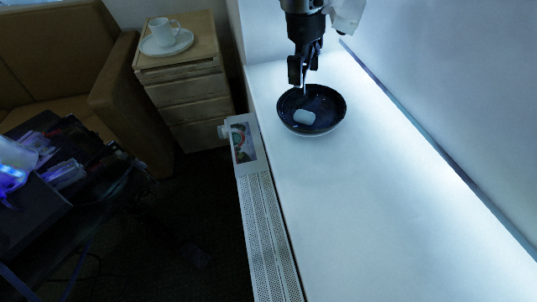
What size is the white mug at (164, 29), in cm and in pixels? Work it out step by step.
Real size: about 13.1 cm
Opposite edges: (154, 36), (179, 22)
Size in the image = sqrt((179 - 154)^2 + (36 - 22)^2) = 29 px
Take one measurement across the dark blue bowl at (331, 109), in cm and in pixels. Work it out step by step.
Real size: about 18.6 cm
Opposite edges: (276, 110), (346, 110)
Size in the image = 346 - 276 = 70 px
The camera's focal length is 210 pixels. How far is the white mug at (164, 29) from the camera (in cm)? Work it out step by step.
Depth = focal length * real size / size in the image = 210 * 13.1 / 29 = 94.9 cm
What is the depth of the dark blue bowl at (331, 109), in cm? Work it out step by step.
Depth = focal length * real size / size in the image = 210 * 18.6 / 70 = 55.8 cm
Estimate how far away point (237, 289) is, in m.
1.03
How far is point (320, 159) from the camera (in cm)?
54.4
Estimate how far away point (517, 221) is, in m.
0.37
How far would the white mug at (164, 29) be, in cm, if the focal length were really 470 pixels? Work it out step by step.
Depth = focal length * real size / size in the image = 470 * 13.1 / 29 = 212.3 cm
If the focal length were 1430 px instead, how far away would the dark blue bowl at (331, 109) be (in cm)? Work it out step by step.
Depth = focal length * real size / size in the image = 1430 * 18.6 / 70 = 380.0 cm
